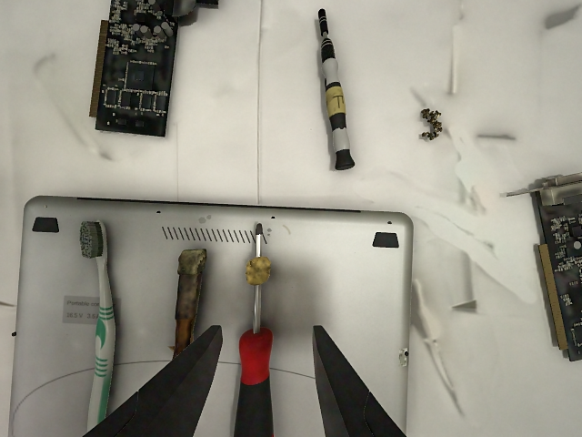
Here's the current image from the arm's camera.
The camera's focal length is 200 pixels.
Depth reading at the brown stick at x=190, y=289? 0.153 m.
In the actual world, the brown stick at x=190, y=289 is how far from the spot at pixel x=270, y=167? 0.119 m.
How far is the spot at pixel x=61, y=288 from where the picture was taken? 0.164 m.
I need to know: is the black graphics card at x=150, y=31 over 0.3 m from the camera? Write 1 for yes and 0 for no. 0
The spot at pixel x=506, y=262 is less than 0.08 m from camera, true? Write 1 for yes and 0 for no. 0
